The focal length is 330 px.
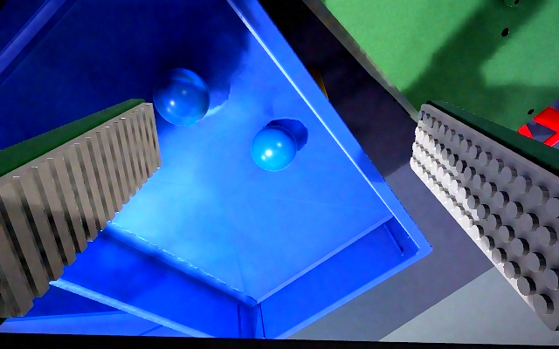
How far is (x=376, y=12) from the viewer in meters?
0.442

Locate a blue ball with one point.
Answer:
[271,150]

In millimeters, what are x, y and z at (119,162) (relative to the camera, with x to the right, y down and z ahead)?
(-41, -3, 86)

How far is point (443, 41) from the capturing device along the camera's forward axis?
489mm

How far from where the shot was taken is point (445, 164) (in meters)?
0.088

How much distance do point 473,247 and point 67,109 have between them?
5.266 ft

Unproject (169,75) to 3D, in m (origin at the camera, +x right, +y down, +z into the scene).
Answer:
(-0.119, -0.107, 0.358)

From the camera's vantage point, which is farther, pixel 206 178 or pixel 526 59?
pixel 526 59

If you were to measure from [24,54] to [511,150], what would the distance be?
1.451 ft

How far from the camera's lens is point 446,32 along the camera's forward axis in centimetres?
48.2

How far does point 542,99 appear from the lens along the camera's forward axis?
0.602 m

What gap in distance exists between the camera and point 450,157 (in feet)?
0.273

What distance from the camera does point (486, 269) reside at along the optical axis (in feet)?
5.341

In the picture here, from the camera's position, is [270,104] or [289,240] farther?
[289,240]

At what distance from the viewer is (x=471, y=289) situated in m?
1.731

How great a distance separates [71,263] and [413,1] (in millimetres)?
504

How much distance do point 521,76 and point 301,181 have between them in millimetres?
413

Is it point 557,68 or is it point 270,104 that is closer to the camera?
point 270,104
